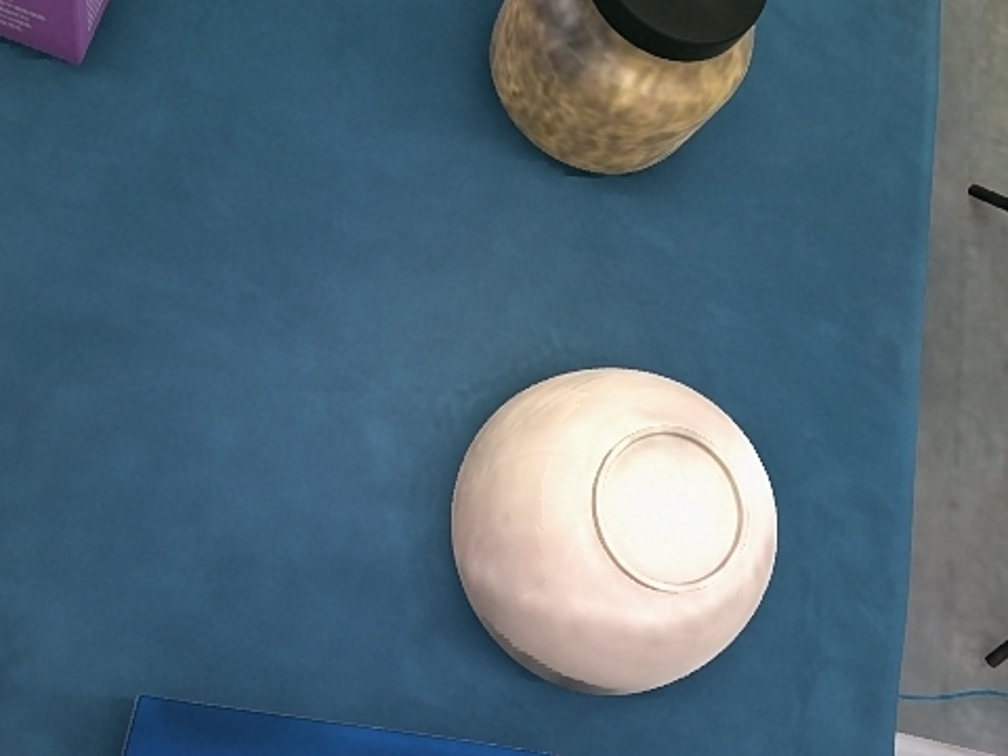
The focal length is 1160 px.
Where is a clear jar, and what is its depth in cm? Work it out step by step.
Pixel: (580, 114)
Edge pixels: (491, 70), (722, 106)
Size in pixels = √((722 - 491)² + (106 - 70)²) = 234 px
Actual size ≈ 8.9 cm
Depth = focal length · actual size / size in pixels = 1160 · 8.9 / 234 = 44.1 cm
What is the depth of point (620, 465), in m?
0.37
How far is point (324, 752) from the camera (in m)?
0.34
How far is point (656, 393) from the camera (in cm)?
38.8
